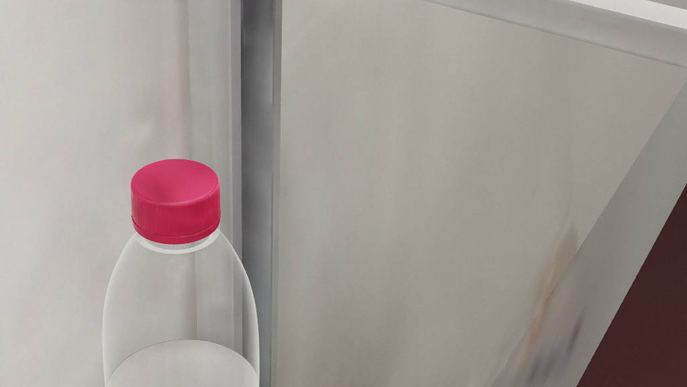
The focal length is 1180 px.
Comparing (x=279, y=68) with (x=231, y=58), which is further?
(x=279, y=68)

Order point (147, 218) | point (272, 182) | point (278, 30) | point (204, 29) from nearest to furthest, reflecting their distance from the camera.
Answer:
point (147, 218) < point (204, 29) < point (278, 30) < point (272, 182)

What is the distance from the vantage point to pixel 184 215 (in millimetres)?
416

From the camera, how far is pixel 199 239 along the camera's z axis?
42.5cm

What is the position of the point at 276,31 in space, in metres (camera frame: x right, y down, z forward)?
(-0.029, -0.071, 0.513)

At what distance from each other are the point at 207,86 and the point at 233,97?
0.01 metres

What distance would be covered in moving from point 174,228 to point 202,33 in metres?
0.10

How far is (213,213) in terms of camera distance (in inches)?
16.76

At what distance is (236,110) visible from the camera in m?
0.50

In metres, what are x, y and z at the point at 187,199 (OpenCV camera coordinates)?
(-0.055, 0.002, 0.416)

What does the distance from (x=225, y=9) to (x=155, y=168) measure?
80mm

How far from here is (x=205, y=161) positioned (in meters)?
0.52

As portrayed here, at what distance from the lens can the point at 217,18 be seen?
18.79 inches

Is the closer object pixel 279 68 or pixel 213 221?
pixel 213 221

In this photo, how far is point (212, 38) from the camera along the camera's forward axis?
484 mm

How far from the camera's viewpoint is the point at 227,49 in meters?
0.48

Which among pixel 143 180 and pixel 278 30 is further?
pixel 278 30

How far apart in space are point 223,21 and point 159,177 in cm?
8.3

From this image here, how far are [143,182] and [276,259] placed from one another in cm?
16.7

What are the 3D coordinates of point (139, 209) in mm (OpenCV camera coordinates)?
(-73, 6, 419)

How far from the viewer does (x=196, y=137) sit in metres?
0.51

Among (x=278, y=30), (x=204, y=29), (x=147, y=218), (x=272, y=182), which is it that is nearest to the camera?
(x=147, y=218)
